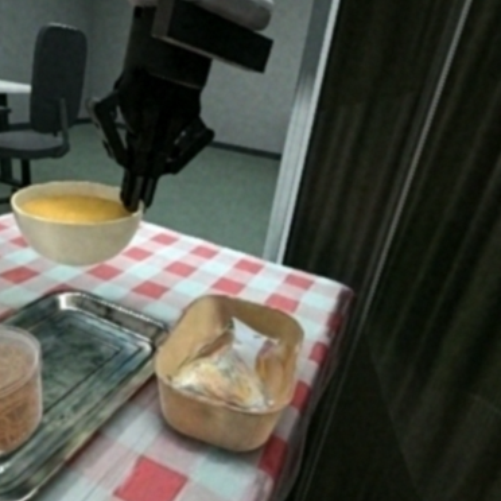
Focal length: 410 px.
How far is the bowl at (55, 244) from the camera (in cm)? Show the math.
Actual size ~ 10.4 cm
Edges: (16, 224), (139, 224)
Apparent size = 139 - 16 = 123 px
Distance from the camera = focal length * actual size / apparent size = 410 * 10.4 / 123 = 34.7 cm
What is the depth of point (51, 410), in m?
0.357
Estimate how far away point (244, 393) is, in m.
0.344
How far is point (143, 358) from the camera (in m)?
0.432
